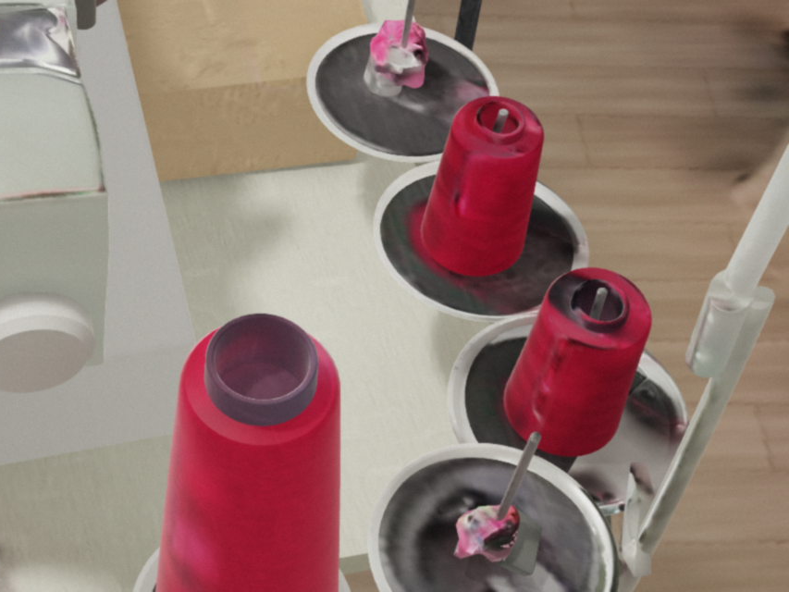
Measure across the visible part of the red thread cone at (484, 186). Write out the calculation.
True size ≈ 5.7 cm
Endpoints: (436, 174), (532, 198)
Apparent size = √((532 - 436)² + (198 - 174)²) = 99 px
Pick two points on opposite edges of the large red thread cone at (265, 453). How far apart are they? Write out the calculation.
True size ≈ 6.8 cm
Endpoints: (170, 452), (340, 455)
Apparent size = √((340 - 170)² + (455 - 452)²) = 170 px
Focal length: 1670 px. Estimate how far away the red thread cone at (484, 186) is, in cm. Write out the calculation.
Depth = focal length · true size / apparent size = 1670 · 5.7 / 99 = 96.2 cm
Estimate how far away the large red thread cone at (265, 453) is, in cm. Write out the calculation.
Depth = focal length · true size / apparent size = 1670 · 6.8 / 170 = 66.8 cm
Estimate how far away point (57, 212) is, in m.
0.763
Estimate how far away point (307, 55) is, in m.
1.146
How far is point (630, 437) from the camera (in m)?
0.934
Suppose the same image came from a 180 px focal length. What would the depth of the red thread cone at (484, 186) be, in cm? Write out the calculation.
Depth = focal length · true size / apparent size = 180 · 5.7 / 99 = 10.4 cm
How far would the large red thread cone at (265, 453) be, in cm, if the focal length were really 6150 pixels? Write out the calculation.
Depth = focal length · true size / apparent size = 6150 · 6.8 / 170 = 246.0 cm
